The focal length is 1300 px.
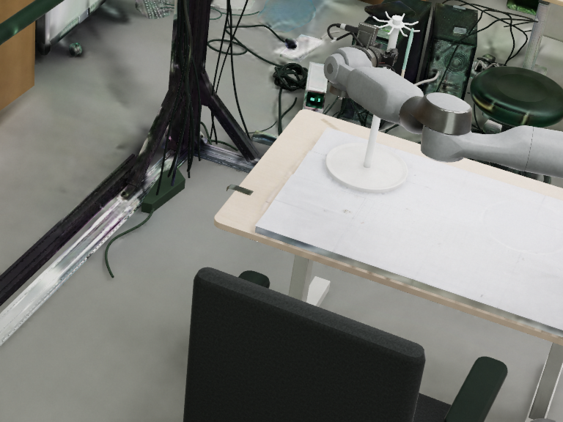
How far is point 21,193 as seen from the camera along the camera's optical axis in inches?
159.75

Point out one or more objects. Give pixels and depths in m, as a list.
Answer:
- white hook stand [347,168]: 3.232 m

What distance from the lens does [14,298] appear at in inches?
143.67

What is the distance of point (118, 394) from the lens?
3392 millimetres

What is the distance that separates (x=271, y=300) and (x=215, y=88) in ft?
8.172

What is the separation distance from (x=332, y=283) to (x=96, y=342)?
754mm

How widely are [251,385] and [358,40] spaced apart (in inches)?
32.72

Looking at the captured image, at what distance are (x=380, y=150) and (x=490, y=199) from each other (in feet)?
1.020

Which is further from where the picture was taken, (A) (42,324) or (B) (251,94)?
(B) (251,94)

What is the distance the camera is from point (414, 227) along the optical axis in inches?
121.24

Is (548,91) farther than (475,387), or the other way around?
(548,91)

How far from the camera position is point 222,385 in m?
2.455

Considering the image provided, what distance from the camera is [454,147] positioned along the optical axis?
97.50 inches

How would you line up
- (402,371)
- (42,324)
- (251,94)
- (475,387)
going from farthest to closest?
(251,94) > (42,324) > (475,387) > (402,371)

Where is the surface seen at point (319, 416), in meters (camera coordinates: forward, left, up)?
(2.386, -0.070, -0.379)

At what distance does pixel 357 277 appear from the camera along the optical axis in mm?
3918

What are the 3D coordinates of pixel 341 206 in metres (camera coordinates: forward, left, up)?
(3.111, -0.143, 0.010)

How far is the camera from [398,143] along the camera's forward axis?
11.202 ft
